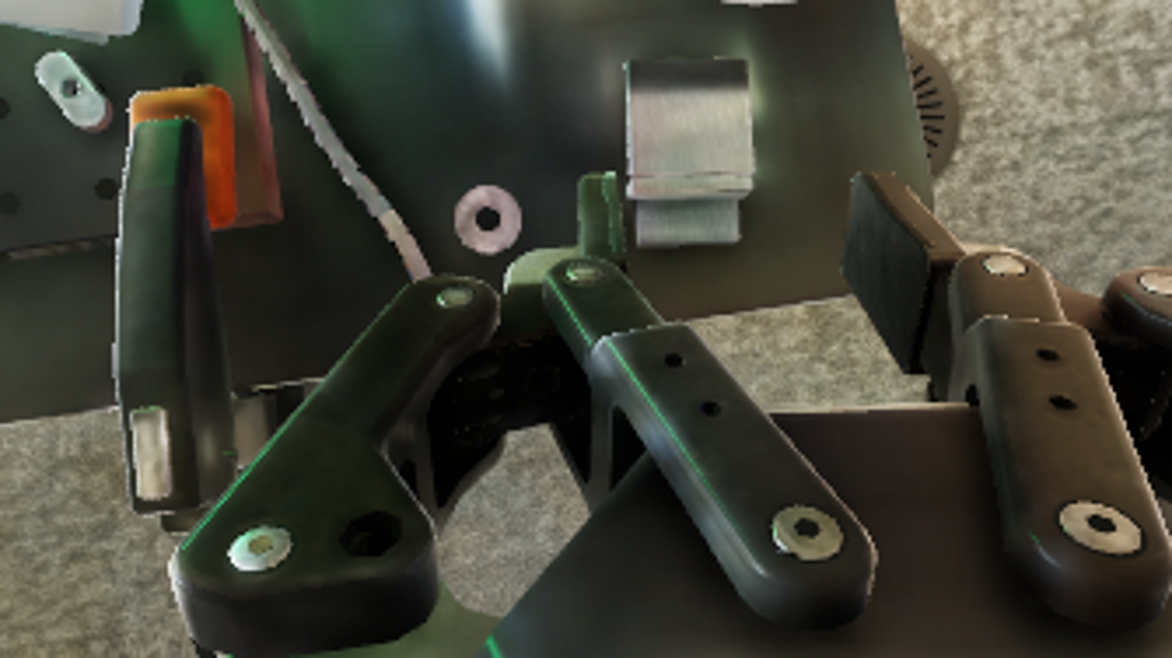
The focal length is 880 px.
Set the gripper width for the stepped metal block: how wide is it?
Approximately 3.1 centimeters.
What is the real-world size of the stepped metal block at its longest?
Approximately 4.8 centimeters.
